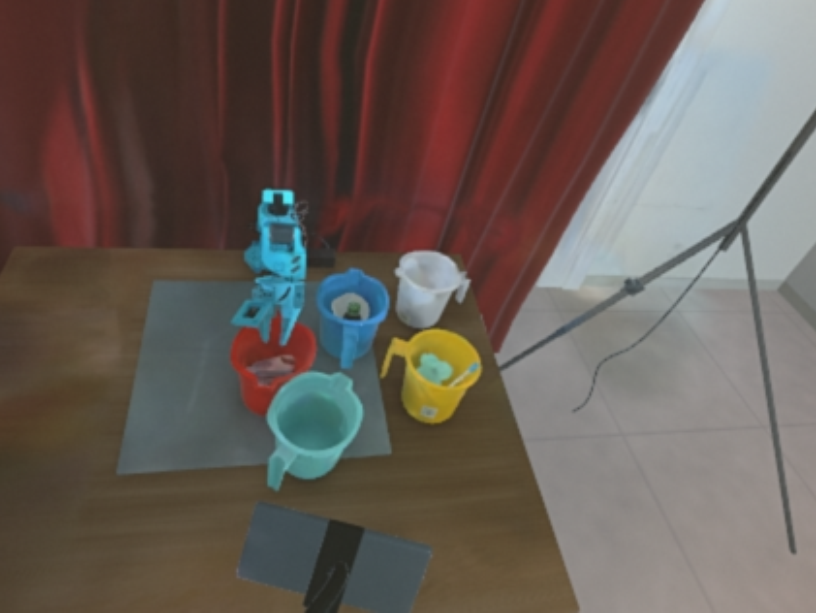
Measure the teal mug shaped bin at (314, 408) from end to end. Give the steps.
Real span ≈ 14.8 cm
Edge pixels: (314, 372), (314, 476)
Span in the image = 476 − 372 = 104 px
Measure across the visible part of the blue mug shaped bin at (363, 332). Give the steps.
Real span ≈ 15.1 cm
Edge pixels: (327, 351), (365, 275)
Span in the image = √((365 − 327)² + (351 − 275)²) = 85 px
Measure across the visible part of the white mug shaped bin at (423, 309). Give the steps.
Real span ≈ 15.1 cm
Edge pixels: (397, 314), (451, 260)
Span in the image = √((451 − 397)² + (314 − 260)²) = 76 px
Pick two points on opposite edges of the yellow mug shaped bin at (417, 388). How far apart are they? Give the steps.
Real span ≈ 14.0 cm
Edge pixels: (391, 343), (462, 395)
Span in the image = √((462 − 391)² + (395 − 343)²) = 88 px
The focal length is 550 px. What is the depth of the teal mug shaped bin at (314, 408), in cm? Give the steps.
Distance from the camera = focal length × real span ÷ span in the image = 550 × 14.8 ÷ 104 = 78.3 cm
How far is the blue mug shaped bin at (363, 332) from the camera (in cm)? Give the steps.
Distance from the camera = focal length × real span ÷ span in the image = 550 × 15.1 ÷ 85 = 97.7 cm
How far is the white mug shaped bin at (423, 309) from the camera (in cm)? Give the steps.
Distance from the camera = focal length × real span ÷ span in the image = 550 × 15.1 ÷ 76 = 109.3 cm
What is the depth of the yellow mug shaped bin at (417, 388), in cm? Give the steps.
Distance from the camera = focal length × real span ÷ span in the image = 550 × 14.0 ÷ 88 = 87.5 cm
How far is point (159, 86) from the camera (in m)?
1.20
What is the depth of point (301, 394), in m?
0.82
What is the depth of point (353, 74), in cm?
124.6
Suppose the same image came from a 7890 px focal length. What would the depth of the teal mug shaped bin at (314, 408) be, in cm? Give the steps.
Distance from the camera = focal length × real span ÷ span in the image = 7890 × 14.8 ÷ 104 = 1122.8 cm
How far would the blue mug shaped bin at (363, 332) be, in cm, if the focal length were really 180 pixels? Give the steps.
Distance from the camera = focal length × real span ÷ span in the image = 180 × 15.1 ÷ 85 = 32.0 cm
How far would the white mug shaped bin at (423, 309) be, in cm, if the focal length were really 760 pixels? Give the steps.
Distance from the camera = focal length × real span ÷ span in the image = 760 × 15.1 ÷ 76 = 151.0 cm
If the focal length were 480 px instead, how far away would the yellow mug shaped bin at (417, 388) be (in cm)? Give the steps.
Distance from the camera = focal length × real span ÷ span in the image = 480 × 14.0 ÷ 88 = 76.4 cm
